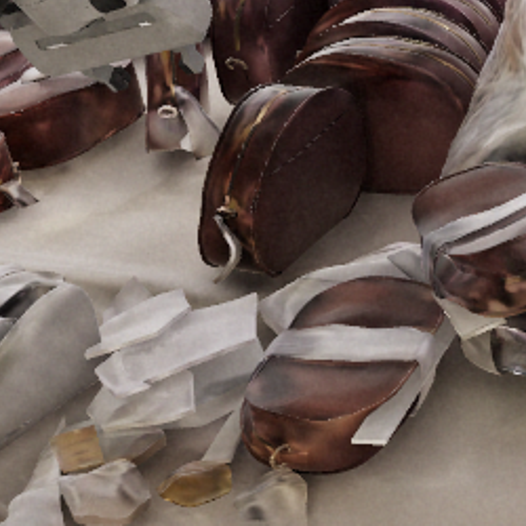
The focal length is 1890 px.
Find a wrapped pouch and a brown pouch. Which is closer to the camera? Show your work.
Wrapped pouch: at (310, 390), depth ≈ 145.6 cm
Brown pouch: at (266, 190), depth ≈ 176.5 cm
Depths: 145.6 < 176.5
Answer: wrapped pouch
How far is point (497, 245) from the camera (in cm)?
145.4
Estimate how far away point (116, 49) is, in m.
1.728
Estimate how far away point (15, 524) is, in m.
1.425
